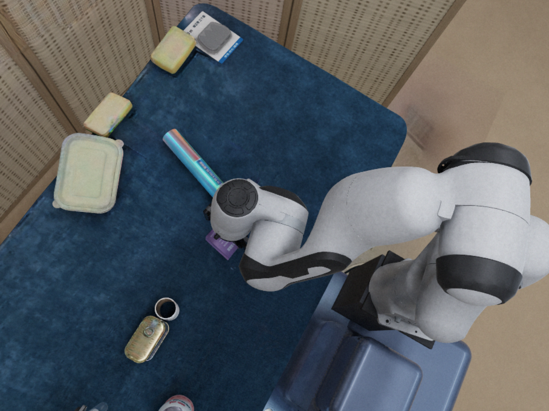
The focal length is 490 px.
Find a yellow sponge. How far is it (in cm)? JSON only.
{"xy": [99, 124], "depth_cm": 123.0}
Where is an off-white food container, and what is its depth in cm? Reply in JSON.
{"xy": [90, 158], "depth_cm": 118.0}
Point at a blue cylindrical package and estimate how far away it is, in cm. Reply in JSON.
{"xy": [198, 165], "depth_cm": 122.6}
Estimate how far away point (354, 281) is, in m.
1.445
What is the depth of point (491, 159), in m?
0.630
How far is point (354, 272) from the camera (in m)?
1.512
